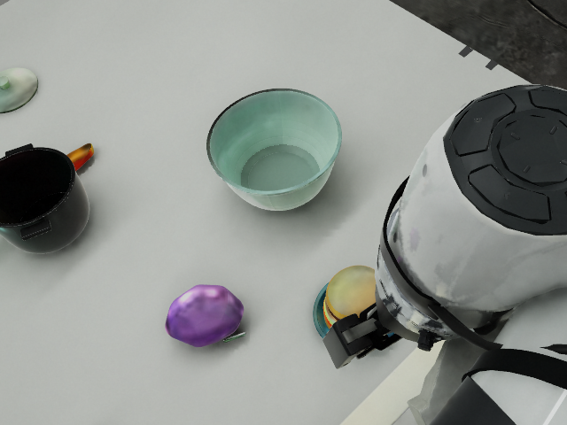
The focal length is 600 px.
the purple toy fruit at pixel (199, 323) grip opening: 0.076 metres
